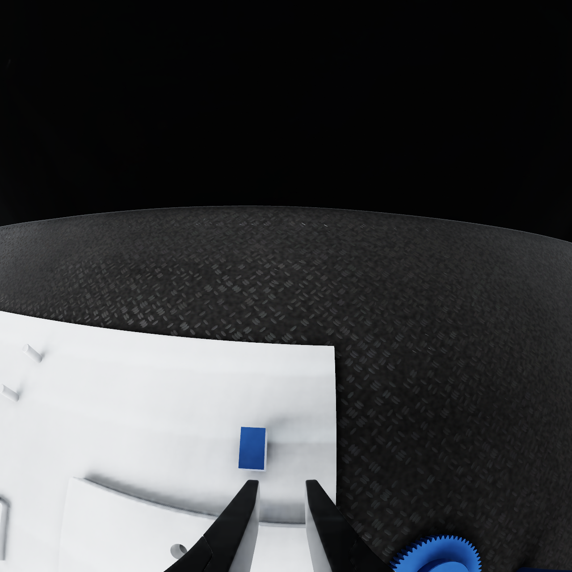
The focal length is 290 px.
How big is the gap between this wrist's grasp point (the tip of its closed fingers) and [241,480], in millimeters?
54

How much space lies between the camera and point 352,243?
26.0cm

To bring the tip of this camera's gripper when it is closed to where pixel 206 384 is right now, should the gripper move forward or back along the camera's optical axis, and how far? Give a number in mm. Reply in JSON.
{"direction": "forward", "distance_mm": 77}

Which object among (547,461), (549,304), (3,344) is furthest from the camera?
(549,304)

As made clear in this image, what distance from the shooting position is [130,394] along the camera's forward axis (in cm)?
16.0

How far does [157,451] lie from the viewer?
0.139 m

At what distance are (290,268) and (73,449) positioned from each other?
0.708ft

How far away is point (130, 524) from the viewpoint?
0.098 m

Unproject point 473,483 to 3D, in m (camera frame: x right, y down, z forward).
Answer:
(0.118, 0.124, 0.125)

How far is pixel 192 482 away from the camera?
129 millimetres

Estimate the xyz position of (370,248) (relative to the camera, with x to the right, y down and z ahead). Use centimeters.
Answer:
(7.7, -3.4, 25.5)

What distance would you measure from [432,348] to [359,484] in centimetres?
10.9

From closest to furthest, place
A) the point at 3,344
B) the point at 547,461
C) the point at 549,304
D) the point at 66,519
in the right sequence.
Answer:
1. the point at 66,519
2. the point at 547,461
3. the point at 3,344
4. the point at 549,304

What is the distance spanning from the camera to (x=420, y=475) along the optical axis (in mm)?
134

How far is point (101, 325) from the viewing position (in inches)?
7.93

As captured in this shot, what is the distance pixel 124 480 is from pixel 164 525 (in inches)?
1.62

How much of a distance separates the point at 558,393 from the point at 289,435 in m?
0.225

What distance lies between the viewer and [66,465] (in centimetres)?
12.3

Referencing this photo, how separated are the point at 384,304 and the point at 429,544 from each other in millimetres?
172

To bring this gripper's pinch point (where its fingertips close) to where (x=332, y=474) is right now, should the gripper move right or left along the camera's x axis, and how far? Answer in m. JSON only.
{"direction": "right", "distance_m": 0.027}

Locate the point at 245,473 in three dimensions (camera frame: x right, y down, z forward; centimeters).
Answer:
(-2.2, 10.2, 13.4)

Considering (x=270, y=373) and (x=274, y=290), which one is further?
(x=274, y=290)

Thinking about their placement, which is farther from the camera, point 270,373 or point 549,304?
point 549,304

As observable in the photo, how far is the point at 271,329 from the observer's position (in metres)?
0.203

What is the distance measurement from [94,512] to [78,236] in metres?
0.290

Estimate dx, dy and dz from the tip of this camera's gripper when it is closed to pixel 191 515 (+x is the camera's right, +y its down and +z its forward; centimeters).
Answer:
(-4.6, 3.7, 1.6)

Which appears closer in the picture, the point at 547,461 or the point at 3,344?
the point at 547,461
